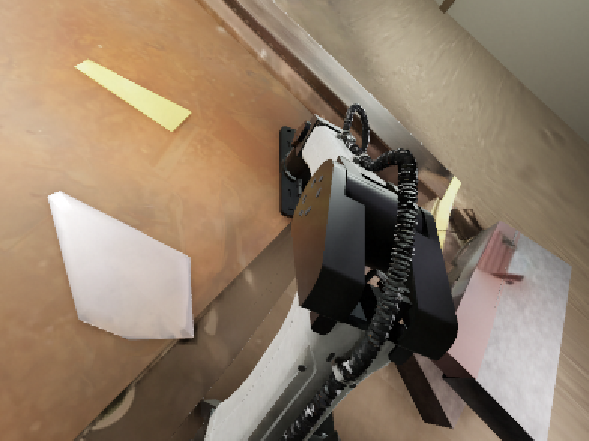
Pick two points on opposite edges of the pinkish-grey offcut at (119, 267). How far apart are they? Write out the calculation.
Real size: about 12.5 cm
Endpoints: (91, 324), (138, 231)
Size in the image = sqrt((138 - 91)^2 + (324 - 231)^2) = 104 px
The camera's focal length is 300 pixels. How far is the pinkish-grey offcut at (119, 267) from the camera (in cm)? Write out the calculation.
Depth = focal length * real size / size in the image = 300 * 12.5 / 104 = 36.1 cm
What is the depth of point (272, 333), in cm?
113.2
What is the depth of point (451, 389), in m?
1.193
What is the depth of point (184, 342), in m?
0.382
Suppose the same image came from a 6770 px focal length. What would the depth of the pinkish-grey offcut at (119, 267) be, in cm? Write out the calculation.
Depth = focal length * real size / size in the image = 6770 * 12.5 / 104 = 813.7 cm
